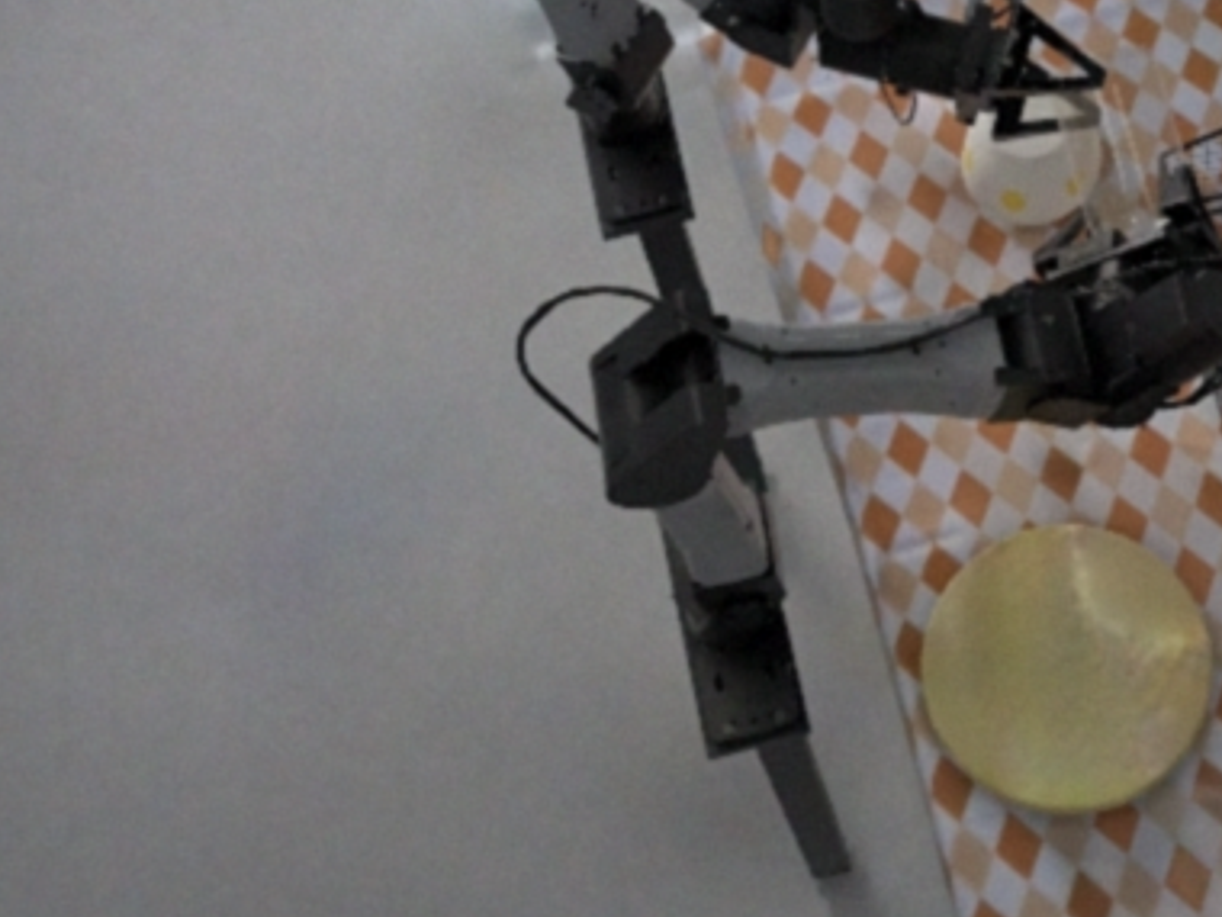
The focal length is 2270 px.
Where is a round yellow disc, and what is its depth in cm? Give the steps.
Position in the image: (1094, 625)
Edge pixels: (922, 669), (1211, 669)
Size in the image = 1211 − 922 = 289 px
True size ≈ 21.6 cm
Distance from the camera = focal length × true size ÷ size in the image = 2270 × 21.6 ÷ 289 = 169.7 cm
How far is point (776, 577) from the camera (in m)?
1.613
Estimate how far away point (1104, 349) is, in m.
1.453
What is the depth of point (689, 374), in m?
1.395
